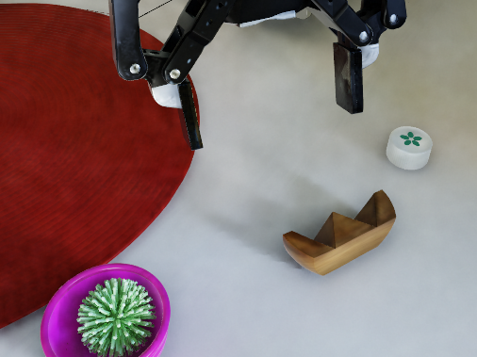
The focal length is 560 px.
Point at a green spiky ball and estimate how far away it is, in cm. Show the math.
Location: (106, 307)
Edge pixels: (78, 314), (153, 323)
Size in pixels = sqrt((153 - 78)^2 + (323 - 314)^2) = 76 px
Actual size: about 3.5 cm
Depth = focal length * actual size / size in pixels = 560 * 3.5 / 76 = 25.8 cm
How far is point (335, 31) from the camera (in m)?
0.310
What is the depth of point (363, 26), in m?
0.289
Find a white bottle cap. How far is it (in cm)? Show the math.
Location: (417, 146)
Edge pixels: (388, 142), (429, 153)
Size in pixels = sqrt((429 - 388)^2 + (153 - 142)^2) = 42 px
Actual size: about 2.9 cm
Depth = focal length * actual size / size in pixels = 560 * 2.9 / 42 = 38.7 cm
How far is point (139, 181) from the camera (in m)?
0.370
